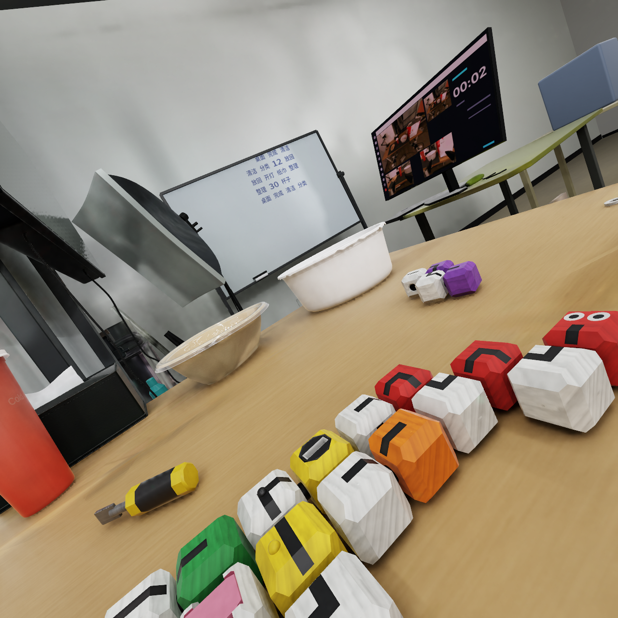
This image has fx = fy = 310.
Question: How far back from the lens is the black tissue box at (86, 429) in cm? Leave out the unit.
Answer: 45.8

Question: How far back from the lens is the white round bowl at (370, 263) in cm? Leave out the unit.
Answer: 53.2

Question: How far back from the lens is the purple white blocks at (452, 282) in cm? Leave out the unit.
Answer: 31.5

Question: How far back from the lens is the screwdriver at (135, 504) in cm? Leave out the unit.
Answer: 22.8

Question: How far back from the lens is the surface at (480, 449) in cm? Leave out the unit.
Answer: 14.5

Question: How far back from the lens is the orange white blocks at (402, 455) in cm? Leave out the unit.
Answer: 12.7

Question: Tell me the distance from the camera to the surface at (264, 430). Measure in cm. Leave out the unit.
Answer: 26.5

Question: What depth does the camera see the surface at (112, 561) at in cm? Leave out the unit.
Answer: 20.3

